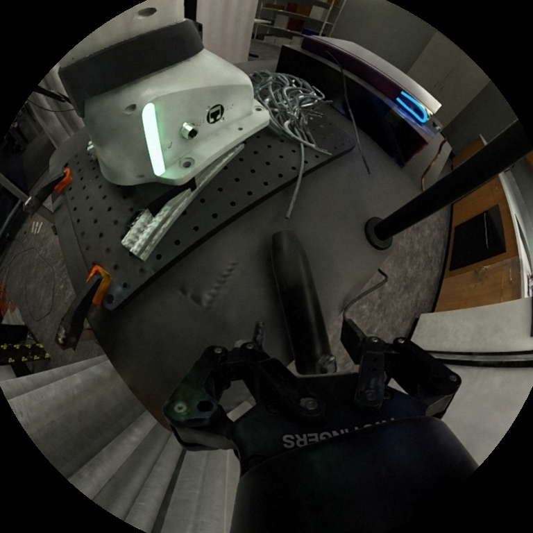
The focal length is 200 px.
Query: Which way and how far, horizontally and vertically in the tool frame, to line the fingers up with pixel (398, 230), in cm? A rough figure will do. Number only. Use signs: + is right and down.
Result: [14, -9]
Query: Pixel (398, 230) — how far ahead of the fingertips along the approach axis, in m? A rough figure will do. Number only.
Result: 0.07
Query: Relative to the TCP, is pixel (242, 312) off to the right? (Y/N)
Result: N
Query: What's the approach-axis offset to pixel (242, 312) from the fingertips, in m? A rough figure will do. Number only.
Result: 0.04
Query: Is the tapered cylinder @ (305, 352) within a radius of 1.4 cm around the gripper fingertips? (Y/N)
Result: N
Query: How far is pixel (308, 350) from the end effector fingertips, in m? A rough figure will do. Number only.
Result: 0.03
